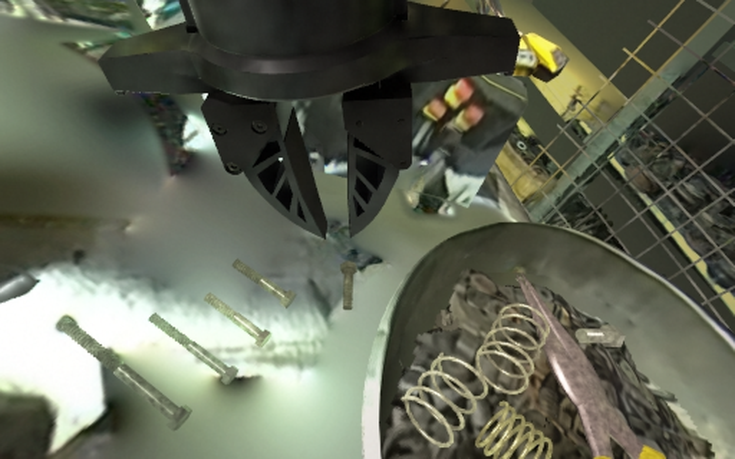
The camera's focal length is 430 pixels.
Which sits in front relative to the camera, the coil spring near (x=419, y=382) or the bolt near (x=349, y=266)? The coil spring
What distance is the spot at (x=572, y=356) from the camera at? 22cm
Do you think the spot at (x=516, y=287) or the spot at (x=562, y=418) is closer to the camera? The spot at (x=562, y=418)
How much is the distance from the coil spring near (x=419, y=382) to the bolt near (x=349, y=266)? 9cm
From this vantage point, how far off is the spot at (x=441, y=105)? 28cm
